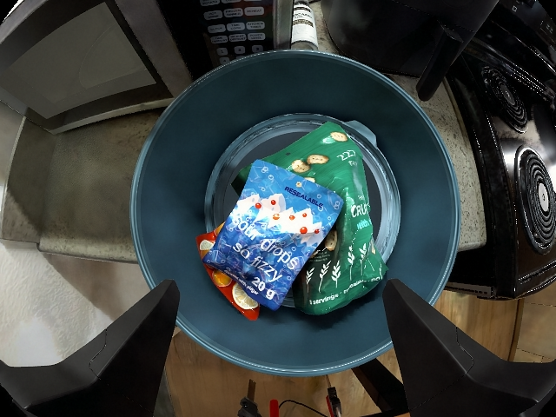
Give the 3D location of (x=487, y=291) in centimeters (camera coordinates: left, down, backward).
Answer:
(-38.2, 15.1, -27.4)

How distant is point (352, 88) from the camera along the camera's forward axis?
220 mm

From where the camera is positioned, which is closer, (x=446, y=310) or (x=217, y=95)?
(x=217, y=95)

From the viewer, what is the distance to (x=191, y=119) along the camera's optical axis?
211 mm

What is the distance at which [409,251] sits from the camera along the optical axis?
21.4 cm

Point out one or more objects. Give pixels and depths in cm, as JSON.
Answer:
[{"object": "blue snack bag", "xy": [268, 237], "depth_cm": 18.4}, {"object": "red snack bag", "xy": [217, 278], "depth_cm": 20.9}, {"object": "air fryer basket", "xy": [420, 32], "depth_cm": 22.6}]

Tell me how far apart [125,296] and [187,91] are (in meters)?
0.707

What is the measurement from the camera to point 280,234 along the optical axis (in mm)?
185

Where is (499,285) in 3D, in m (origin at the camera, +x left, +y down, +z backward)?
(-0.381, 0.132, -0.245)

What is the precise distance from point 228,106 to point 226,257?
0.527ft

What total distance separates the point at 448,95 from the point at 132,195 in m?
0.550

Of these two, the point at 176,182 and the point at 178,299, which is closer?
the point at 178,299

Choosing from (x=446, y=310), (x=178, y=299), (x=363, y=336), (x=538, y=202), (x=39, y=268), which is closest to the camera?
(x=178, y=299)

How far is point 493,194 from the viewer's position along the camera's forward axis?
0.909 feet

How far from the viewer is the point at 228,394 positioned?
988mm

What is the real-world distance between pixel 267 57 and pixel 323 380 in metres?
1.400

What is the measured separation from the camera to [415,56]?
276 mm

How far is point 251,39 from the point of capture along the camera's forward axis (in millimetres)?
186
